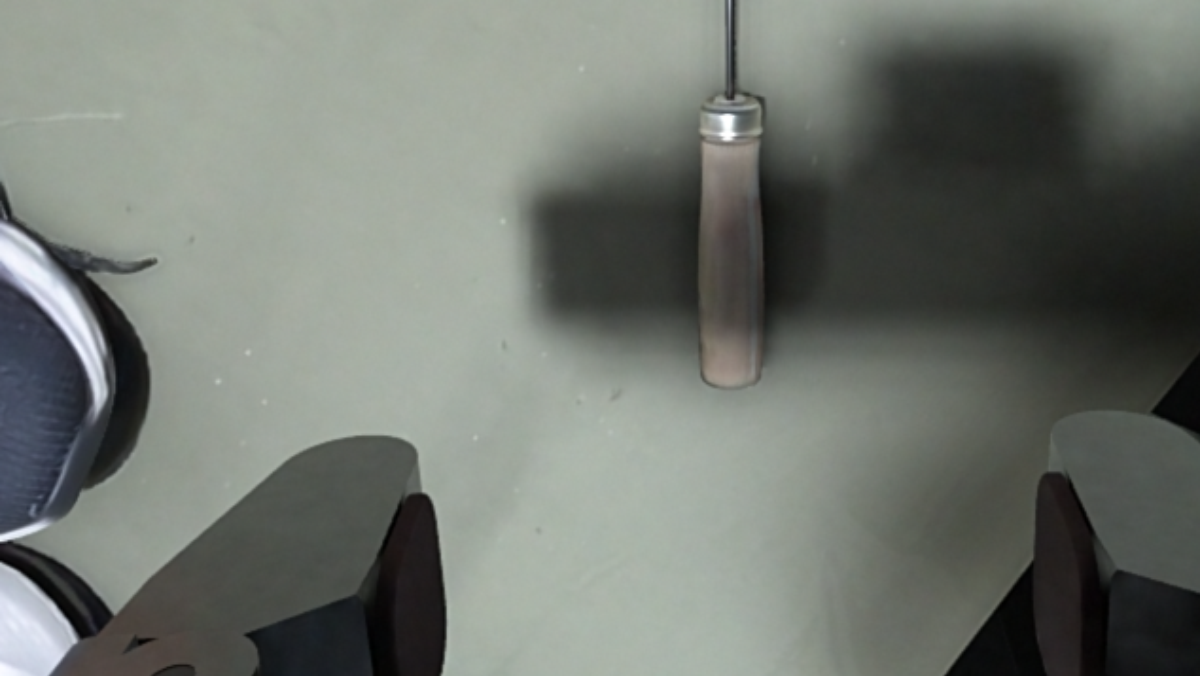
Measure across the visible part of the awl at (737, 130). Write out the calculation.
Physical span ≈ 1.7 cm
Edges: (698, 130), (762, 130)
Apparent span = 762 - 698 = 64 px
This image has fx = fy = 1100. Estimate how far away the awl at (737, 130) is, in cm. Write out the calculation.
Depth = focal length * physical span / apparent span = 1100 * 1.7 / 64 = 29.2 cm
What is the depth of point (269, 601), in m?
0.13
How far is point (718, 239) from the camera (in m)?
0.30
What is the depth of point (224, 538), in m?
0.15
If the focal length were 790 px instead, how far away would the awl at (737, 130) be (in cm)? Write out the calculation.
Depth = focal length * physical span / apparent span = 790 * 1.7 / 64 = 21.0 cm
